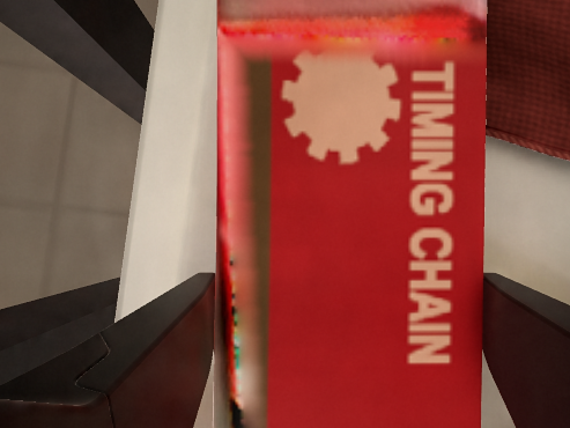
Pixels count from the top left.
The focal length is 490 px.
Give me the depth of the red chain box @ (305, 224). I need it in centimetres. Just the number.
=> 10.4
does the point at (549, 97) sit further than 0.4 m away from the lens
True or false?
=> False
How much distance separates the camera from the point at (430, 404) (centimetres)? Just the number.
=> 10.3
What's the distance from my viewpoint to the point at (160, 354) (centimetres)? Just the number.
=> 7.5
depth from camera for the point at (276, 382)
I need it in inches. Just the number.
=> 4.1
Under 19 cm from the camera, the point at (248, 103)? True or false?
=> True
